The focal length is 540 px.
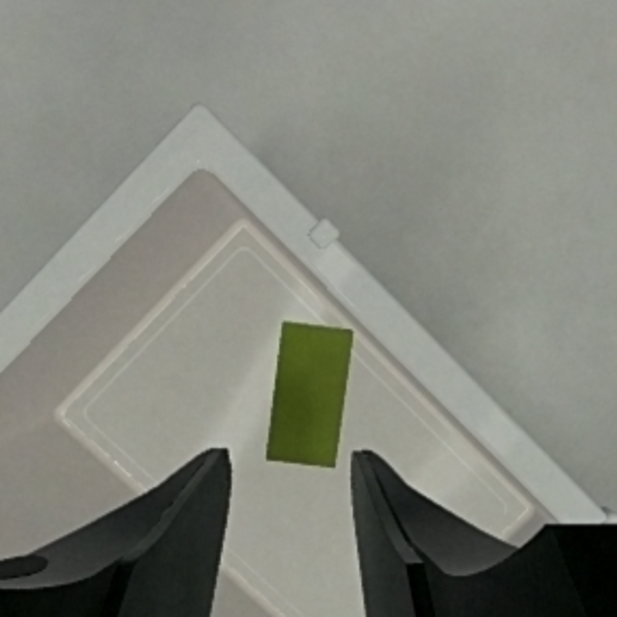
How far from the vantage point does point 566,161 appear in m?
0.204

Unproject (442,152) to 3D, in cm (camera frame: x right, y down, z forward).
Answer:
(5.1, -5.5, 20.4)

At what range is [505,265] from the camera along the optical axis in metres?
0.204

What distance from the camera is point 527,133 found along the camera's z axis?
204 mm

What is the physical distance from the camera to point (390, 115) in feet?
0.669

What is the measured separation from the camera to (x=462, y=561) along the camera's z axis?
0.066 meters

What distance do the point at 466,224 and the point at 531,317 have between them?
44 millimetres

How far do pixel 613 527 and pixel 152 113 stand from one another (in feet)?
0.671

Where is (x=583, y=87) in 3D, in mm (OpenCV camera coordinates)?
(102, -79, 203)

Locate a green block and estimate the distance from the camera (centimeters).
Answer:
(302, 377), 18.9 centimeters

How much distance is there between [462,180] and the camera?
20.4 centimetres

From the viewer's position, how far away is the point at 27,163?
0.672 ft

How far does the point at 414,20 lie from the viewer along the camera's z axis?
0.204m
